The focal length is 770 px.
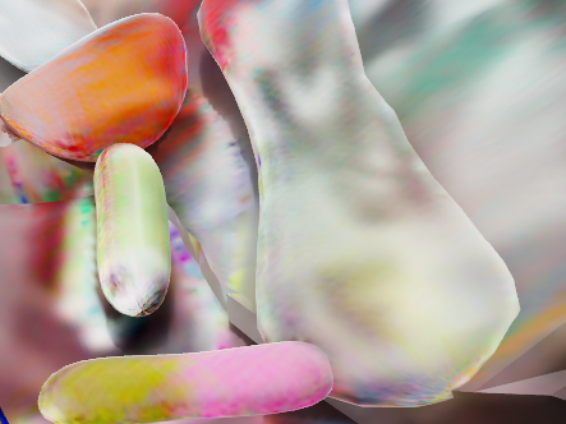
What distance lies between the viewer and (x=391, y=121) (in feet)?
0.38

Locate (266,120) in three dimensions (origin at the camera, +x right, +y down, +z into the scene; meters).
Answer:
(-0.003, -0.014, 0.124)

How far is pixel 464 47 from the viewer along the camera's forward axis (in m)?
0.11

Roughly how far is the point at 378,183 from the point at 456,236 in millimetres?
14

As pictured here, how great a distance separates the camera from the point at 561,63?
10.1 centimetres

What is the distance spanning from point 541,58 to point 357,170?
26 millimetres

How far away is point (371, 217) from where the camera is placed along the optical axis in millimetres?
105

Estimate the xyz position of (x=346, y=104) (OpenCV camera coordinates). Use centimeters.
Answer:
(0.9, -1.6, 12.0)

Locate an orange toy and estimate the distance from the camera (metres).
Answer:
[146, 81], 0.138 metres

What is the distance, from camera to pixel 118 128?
13.5cm

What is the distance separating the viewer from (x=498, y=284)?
96 millimetres

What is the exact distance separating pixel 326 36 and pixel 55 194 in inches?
2.25

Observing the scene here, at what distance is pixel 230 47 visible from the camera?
0.13 metres

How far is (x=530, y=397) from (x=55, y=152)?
0.279 feet

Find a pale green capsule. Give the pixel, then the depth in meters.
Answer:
(147,252), 0.114 meters

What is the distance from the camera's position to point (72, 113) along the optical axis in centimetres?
13.1
